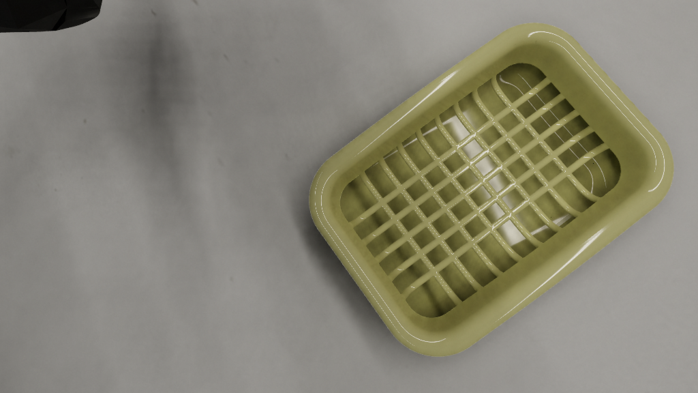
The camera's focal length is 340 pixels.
(1) What's the depth of point (270, 286) in this frame, in mm?
Solution: About 158 mm
(2) How long would a straight line from point (487, 20) to the light green soap dish located at (617, 128) be, in mm?
Solution: About 79 mm
(3) Which is the closer of the two, the light green soap dish located at (617, 128) or point (178, 157)?
Solution: The light green soap dish located at (617, 128)
(4) dist point (190, 69) to point (178, 157), in mm?
Solution: About 46 mm
(5) Please compute the straight-line distance between point (270, 286) and point (693, 235). Report lengths in mm.
Solution: About 191 mm
(6) Give me the direct distance from point (243, 384) to point (476, 30). Report lengths in mm.
Solution: About 200 mm
(7) how far away is point (476, 30) from the camera in this shot
Report lengths in mm.
Solution: About 167 mm
